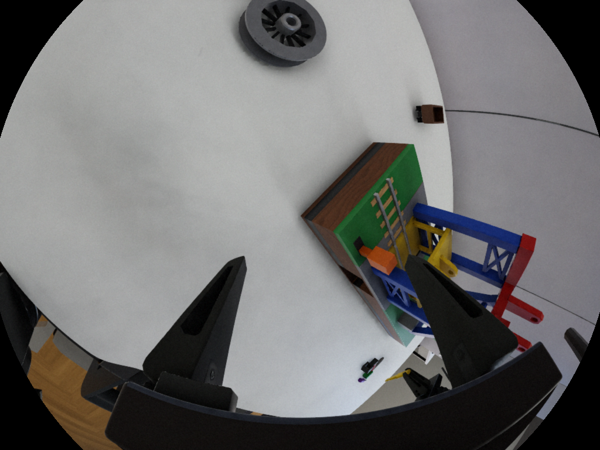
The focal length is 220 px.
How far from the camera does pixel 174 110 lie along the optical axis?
0.364ft

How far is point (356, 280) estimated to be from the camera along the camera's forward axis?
24.8 centimetres

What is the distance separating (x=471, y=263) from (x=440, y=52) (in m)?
0.334

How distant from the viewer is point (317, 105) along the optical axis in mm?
165

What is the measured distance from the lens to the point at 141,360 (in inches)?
5.43

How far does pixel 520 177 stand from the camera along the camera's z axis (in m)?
0.233

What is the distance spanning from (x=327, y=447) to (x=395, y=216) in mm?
183

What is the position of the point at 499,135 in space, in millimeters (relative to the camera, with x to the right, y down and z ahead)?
(339, -152, 230)

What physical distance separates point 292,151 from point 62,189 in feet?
0.591

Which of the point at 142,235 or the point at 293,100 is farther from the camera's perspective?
the point at 293,100

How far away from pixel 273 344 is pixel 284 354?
30 mm

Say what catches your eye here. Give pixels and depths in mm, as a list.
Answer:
- sheave [262,43]: 106 mm
- tub [429,113]: 218 mm

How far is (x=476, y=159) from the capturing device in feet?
0.978

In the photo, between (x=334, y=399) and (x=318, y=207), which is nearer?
(x=318, y=207)

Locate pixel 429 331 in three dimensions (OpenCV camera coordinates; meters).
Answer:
(0.169, 0.139, 0.222)

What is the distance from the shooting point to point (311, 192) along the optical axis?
0.618 feet

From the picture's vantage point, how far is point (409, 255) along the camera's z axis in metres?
0.105

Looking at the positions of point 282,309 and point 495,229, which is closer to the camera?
point 495,229
